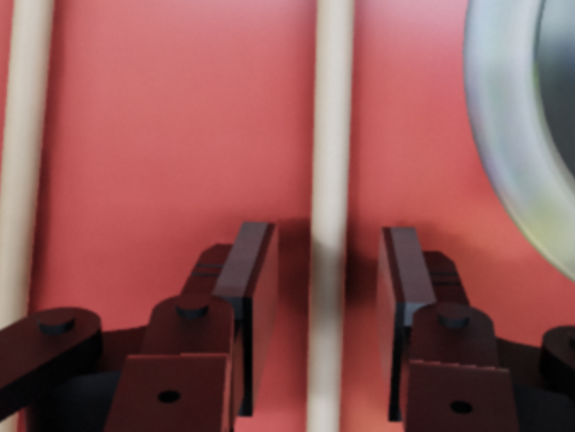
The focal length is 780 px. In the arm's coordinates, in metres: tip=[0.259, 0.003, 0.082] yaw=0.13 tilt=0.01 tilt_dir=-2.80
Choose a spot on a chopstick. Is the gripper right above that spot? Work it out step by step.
Chopstick: at (323, 318)
Where the gripper would land: (327, 271)
Error right in the picture ≈ 0.000 m
Error up in the picture ≈ -0.011 m
Picture right, in the arm's axes = (cos(yaw), sin(yaw)) = (cos(0.13), sin(0.13)) = (0.992, 0.130)
Picture up, in the arm's axes = (-sin(yaw), cos(yaw)) = (-0.130, 0.992)
Move = error right * picture right + error up * picture up = 0.000 * (0.992, 0.130) + (-0.011) * (-0.130, 0.992) = (0.001, -0.011) m
Target = tip + move = (0.259, 0.003) + (0.001, -0.011) = (0.260, -0.008) m
Length of the move = sqrt(0.001^2 + (-0.011)^2) = 0.011 m
Lined up (within 0.02 m)? 0.011 < 0.02, so yes
